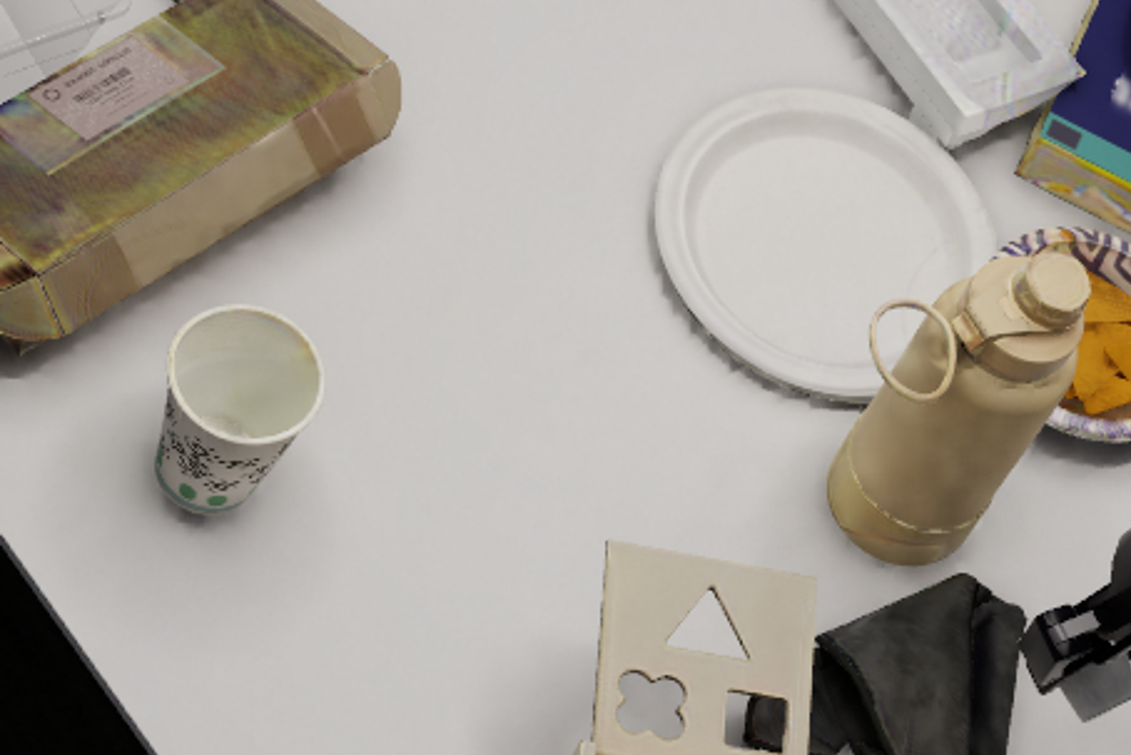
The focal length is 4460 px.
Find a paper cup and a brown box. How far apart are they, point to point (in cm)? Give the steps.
Paper cup: pixel (230, 350), depth ≈ 252.4 cm
Brown box: pixel (83, 235), depth ≈ 253.0 cm
Difference across the image ≈ 10.6 cm
Depth difference = 253.0 − 252.4 = 0.6 cm
Total distance = √(difference across the image² + depth difference²) = √(10.6² + 0.6²) = 10.6 cm
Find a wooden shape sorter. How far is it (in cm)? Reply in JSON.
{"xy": [626, 641], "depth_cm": 244.5}
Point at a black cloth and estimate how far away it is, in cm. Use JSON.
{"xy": [942, 683], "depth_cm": 259.6}
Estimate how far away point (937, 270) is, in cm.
279.0
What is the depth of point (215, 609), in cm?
252.7
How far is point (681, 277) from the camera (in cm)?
271.2
